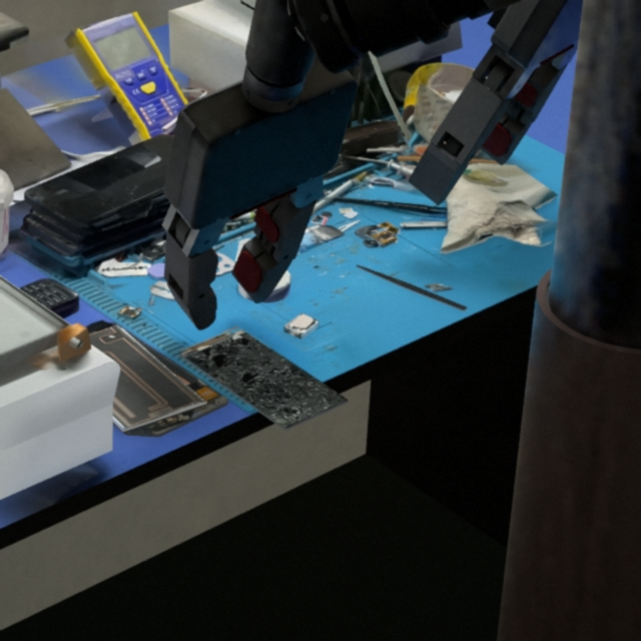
does the repair mat @ (318, 280) sit further than 4.2 meters away from the lens
Return a boolean.
false

does the shattered phone screen @ (266, 385) sit further than 1 meter away from the lens
Return a boolean.
true

does the point at (389, 150) sit further than 4 meters away from the lens
Return a boolean.
false

does the point at (573, 194) sit further than 1 meter away from the lens
Return a boolean.
true

